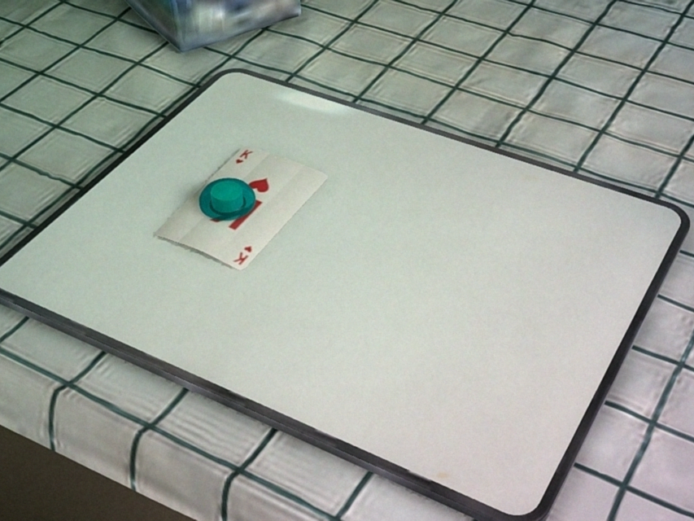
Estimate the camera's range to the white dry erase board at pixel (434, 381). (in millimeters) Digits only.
482
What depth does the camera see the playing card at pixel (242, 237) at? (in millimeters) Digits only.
551
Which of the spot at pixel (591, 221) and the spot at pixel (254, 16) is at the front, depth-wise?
spot at pixel (591, 221)
